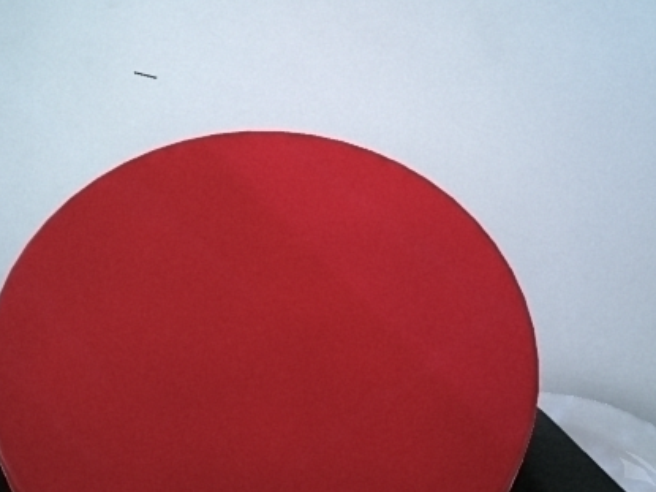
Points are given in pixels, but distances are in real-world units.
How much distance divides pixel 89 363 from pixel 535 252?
16.1 centimetres

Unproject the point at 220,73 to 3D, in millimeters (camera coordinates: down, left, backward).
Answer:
(-38, 24, -267)

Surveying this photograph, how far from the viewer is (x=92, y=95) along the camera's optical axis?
0.858 feet

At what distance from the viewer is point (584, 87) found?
271 millimetres

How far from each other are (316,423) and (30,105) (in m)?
0.182

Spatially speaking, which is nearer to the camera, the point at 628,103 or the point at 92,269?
the point at 92,269

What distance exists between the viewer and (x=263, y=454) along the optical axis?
9.2 cm

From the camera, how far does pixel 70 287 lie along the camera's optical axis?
0.328 feet

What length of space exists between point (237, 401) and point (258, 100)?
17.5cm

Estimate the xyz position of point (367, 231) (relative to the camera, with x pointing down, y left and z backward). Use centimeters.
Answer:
(-0.1, -0.3, -10.4)

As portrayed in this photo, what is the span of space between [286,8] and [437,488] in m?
0.203

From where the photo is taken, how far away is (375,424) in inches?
3.71

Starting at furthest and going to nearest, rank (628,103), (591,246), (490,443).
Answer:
(628,103) > (591,246) > (490,443)

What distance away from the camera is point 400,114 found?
264mm

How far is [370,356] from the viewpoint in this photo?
9.8cm

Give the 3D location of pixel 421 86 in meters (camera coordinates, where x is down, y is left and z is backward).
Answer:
(-0.036, -0.021, -0.269)

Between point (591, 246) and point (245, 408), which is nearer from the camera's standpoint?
point (245, 408)

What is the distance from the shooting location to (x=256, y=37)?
27.4cm

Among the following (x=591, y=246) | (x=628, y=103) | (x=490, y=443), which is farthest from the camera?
(x=628, y=103)

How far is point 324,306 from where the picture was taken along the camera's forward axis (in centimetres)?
10.0

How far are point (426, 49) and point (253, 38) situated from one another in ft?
0.129

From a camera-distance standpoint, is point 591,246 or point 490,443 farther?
point 591,246

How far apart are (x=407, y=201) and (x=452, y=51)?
17.5cm
